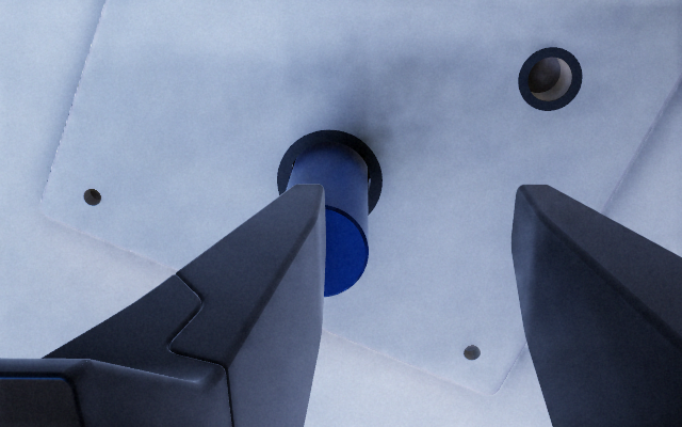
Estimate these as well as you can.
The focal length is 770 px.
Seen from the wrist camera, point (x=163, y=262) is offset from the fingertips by 51 mm to the left.
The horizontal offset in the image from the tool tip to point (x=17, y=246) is 88 mm to the left.
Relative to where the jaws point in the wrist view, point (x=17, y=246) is 39 mm down.
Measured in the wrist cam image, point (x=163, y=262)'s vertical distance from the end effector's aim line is 37 mm down.
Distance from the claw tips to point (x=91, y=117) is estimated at 82 mm.
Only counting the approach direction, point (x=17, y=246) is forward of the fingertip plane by 54 mm.
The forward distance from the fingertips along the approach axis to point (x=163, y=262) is 45 mm.
